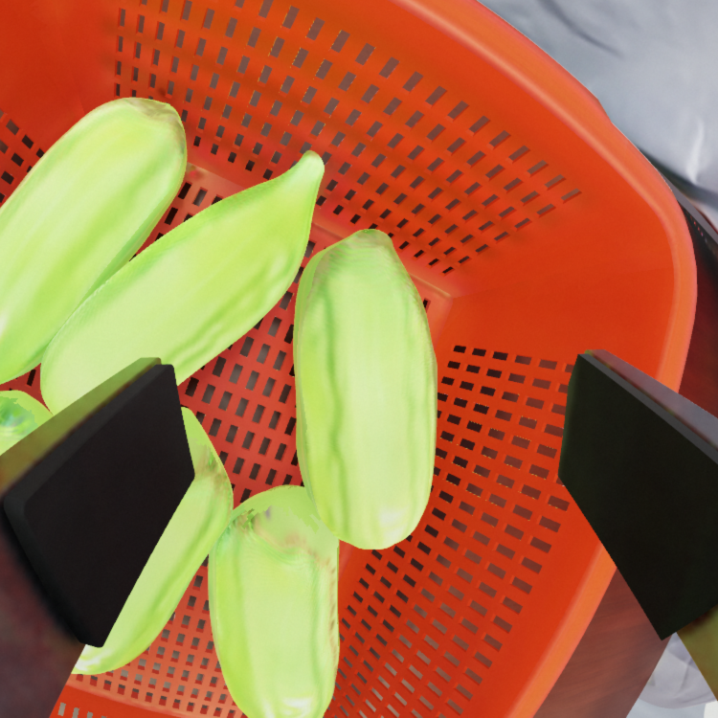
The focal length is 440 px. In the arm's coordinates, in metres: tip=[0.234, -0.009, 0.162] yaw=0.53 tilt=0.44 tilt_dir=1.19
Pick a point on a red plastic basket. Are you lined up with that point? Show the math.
Red plastic basket: pixel (49, 45)
Where the gripper would land: (278, 370)
Offset right in the image ≈ -0.091 m
Offset up in the image ≈ 0.116 m
Image right, in the arm's axes = (cos(yaw), sin(yaw)) = (cos(0.53), sin(0.53)) = (0.863, 0.506)
Image up, in the arm's axes = (-sin(yaw), cos(yaw)) = (-0.506, 0.863)
Move = offset right × image right + offset up × image up = -0.091 × (0.863, 0.506) + 0.116 × (-0.506, 0.863) = (-0.137, 0.054) m
Target = tip + move = (0.234, -0.009) + (-0.137, 0.054) = (0.097, 0.045) m
Distance to move = √((-0.137)² + 0.054²) = 0.147 m
Lined up (within 0.02 m)? 0.147 ≥ 0.02, so no
